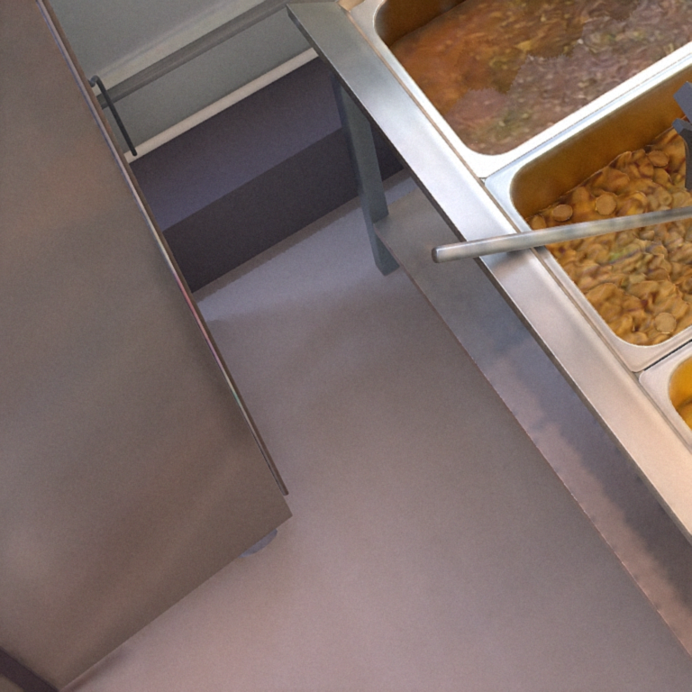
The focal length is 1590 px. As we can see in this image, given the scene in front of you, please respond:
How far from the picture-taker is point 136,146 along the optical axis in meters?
2.740

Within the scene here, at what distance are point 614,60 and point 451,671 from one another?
1007 millimetres

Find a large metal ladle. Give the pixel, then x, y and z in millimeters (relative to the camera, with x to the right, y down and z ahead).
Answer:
[532,237], at (229, -134, 1959)

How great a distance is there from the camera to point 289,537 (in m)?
2.690

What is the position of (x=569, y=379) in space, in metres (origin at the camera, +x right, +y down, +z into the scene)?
(0.268, 0.040, 1.904)

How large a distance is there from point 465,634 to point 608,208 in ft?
2.677

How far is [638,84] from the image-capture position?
2.063 meters

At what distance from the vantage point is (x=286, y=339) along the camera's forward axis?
112.03 inches

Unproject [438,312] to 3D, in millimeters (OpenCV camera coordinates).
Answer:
(152, -55, 2611)

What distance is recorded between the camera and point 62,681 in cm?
251.5

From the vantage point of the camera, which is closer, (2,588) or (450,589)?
(2,588)

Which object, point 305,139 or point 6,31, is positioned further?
point 305,139

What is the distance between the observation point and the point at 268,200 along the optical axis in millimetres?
2795

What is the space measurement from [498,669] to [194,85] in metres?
1.092

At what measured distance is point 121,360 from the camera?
1.892 meters

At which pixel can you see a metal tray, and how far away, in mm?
[555,172], 2091 mm

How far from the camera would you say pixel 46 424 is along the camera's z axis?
189.3cm

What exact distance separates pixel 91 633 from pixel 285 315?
0.709 meters
